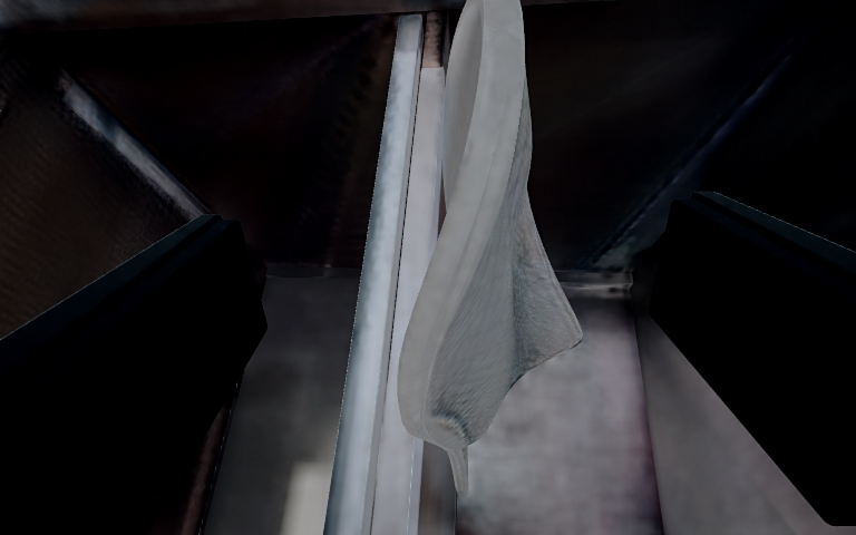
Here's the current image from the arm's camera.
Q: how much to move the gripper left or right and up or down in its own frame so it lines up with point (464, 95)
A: 0.6 cm right; 2.3 cm up
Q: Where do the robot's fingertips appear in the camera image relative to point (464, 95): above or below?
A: below
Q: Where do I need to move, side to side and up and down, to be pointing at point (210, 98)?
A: 18.4 cm left; 0.2 cm up
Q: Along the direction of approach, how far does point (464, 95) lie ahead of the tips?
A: 6.5 cm
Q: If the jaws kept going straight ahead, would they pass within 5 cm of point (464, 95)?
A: yes
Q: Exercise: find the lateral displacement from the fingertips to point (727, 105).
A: 21.9 cm right
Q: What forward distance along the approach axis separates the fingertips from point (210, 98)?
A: 30.5 cm
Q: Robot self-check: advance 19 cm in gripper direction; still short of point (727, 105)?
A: yes
